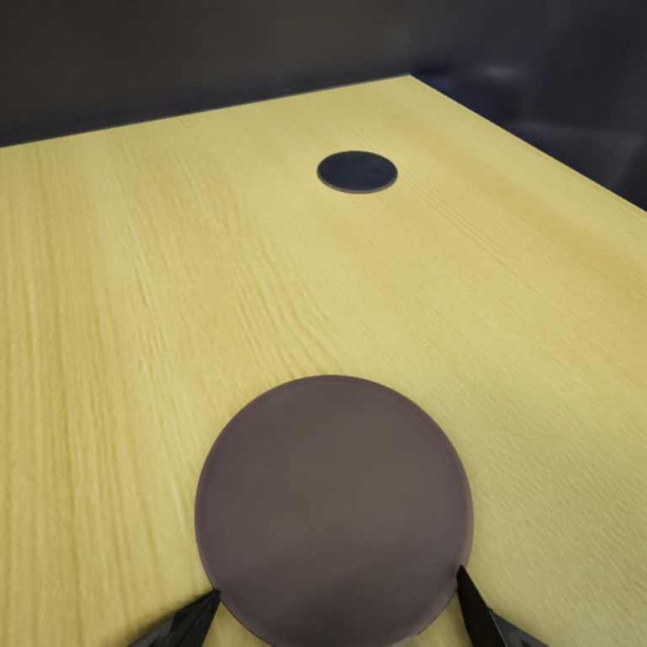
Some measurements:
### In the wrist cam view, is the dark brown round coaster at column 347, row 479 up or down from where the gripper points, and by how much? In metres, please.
0.021 m up.

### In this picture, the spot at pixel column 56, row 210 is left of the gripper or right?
Left.

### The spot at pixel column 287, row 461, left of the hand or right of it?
Left.

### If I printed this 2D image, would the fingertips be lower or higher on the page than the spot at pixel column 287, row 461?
Lower.

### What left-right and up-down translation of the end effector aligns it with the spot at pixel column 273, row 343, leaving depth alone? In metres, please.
0.029 m to the left / 0.060 m up.

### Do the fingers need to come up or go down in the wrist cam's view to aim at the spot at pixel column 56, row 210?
Up.

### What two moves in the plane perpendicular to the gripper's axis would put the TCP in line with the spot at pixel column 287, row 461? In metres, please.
0.018 m to the left / 0.026 m up.

